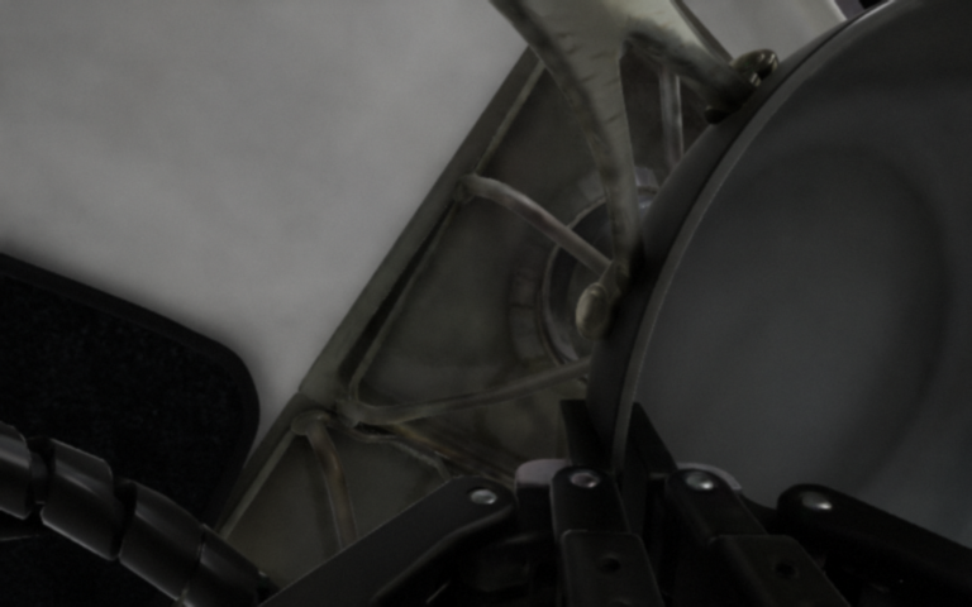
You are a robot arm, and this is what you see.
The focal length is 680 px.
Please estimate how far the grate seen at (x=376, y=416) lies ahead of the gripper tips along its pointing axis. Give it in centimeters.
7.3
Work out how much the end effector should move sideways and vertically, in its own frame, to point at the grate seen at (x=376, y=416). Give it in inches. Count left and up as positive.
(2.6, -1.0)
